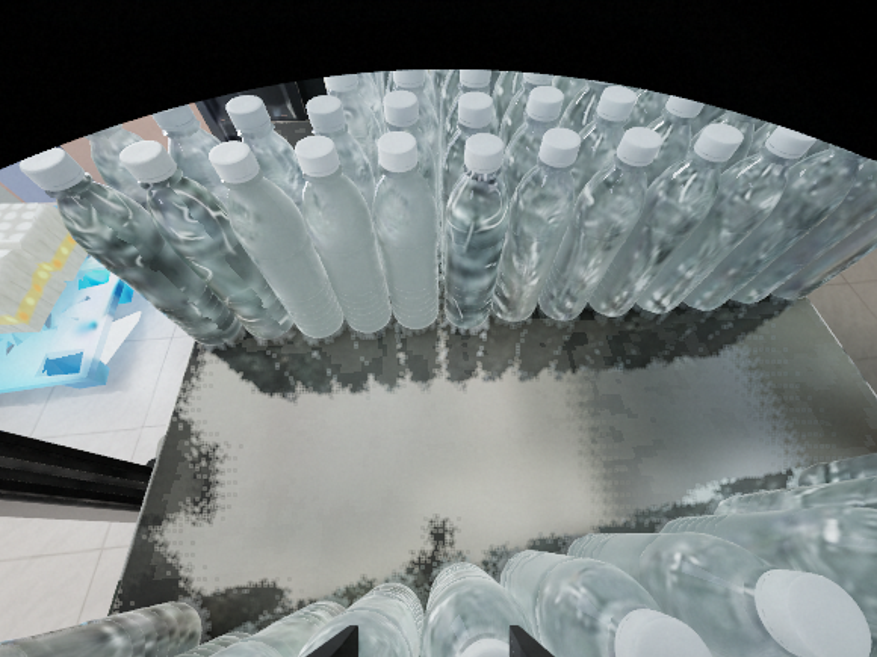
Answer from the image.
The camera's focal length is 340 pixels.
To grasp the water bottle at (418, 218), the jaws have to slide left.
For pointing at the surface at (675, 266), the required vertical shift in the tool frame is up.
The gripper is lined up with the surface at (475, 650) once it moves 0.014 meters to the right and 0.018 meters down.
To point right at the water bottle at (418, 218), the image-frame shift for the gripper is up.
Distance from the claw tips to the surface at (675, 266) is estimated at 0.417 meters.
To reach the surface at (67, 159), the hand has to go left.
